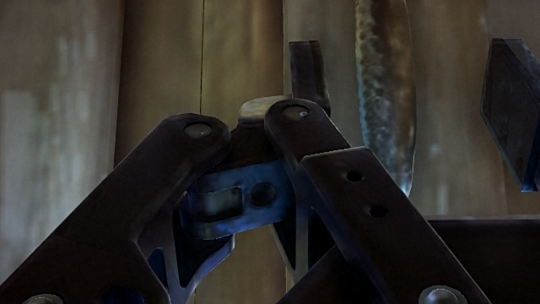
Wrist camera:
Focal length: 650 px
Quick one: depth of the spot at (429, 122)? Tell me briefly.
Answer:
Roughly 173 mm.
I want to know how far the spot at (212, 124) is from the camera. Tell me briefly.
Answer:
Depth: 119 mm.
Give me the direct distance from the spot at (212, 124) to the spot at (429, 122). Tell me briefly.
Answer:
~76 mm
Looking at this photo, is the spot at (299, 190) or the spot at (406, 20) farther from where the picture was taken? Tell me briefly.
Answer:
Probably the spot at (406, 20).
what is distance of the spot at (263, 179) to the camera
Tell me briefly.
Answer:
Its depth is about 121 mm.
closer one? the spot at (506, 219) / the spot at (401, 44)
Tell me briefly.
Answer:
The spot at (506, 219) is in front.
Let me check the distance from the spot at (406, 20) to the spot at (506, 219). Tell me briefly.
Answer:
Around 75 mm.
